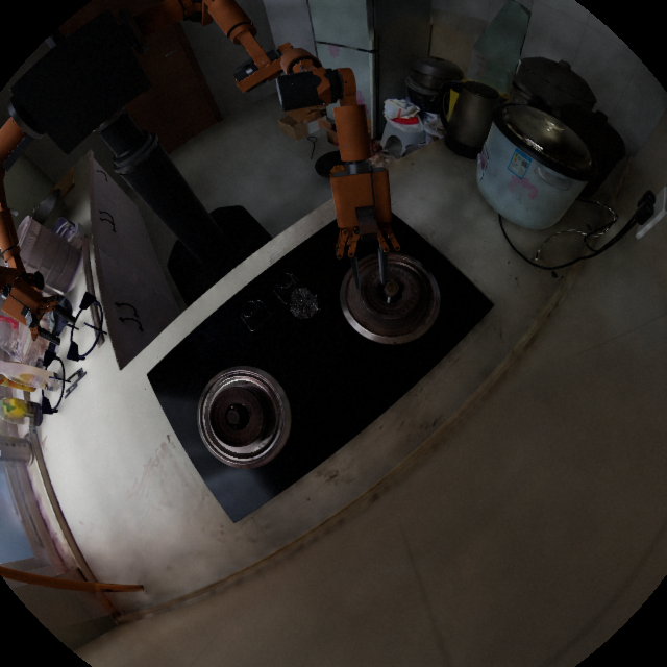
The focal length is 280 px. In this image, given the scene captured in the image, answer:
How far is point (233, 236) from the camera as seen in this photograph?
1165 mm

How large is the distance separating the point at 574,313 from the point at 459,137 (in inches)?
24.44

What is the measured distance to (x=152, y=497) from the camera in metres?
0.507

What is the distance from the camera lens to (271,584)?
325 mm

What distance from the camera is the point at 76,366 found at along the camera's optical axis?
2.095 feet

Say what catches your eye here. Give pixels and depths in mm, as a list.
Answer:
- rice cooker [509,177]: 504 mm

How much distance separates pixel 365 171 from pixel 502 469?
0.402 metres

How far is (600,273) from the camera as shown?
36.5 cm

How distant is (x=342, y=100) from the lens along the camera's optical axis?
28.9 cm

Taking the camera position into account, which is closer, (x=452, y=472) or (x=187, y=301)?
(x=452, y=472)

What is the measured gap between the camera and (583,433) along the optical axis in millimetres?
151

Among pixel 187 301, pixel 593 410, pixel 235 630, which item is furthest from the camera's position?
pixel 187 301

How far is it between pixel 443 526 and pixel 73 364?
1.045 m

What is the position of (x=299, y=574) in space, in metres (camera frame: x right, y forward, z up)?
(-0.050, 0.310, -0.356)

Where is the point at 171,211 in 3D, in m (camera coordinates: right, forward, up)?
(-0.537, 0.774, 0.406)

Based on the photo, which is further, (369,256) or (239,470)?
(369,256)

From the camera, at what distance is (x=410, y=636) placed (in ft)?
0.318

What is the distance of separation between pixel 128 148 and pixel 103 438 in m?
0.805
